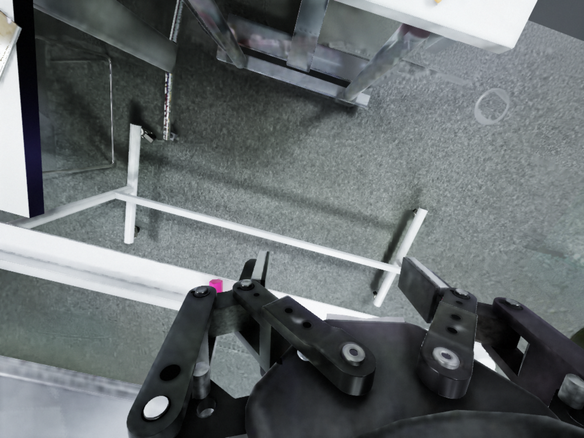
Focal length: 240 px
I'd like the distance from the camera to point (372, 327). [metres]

It's 0.088 metres away.

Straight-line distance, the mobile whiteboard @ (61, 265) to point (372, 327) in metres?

My estimate is 0.685 metres.

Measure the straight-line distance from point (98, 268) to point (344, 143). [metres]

It's about 0.953 metres.

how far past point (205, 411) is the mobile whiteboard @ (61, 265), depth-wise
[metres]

The mobile whiteboard @ (61, 265) is 0.447 metres farther back.

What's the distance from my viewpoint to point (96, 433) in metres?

Looks like 0.290 metres.

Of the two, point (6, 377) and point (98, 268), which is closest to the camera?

Point (6, 377) is closest.

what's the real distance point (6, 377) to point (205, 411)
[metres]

Roughly 0.455 metres in a straight line.

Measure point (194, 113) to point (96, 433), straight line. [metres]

Approximately 1.041 metres.

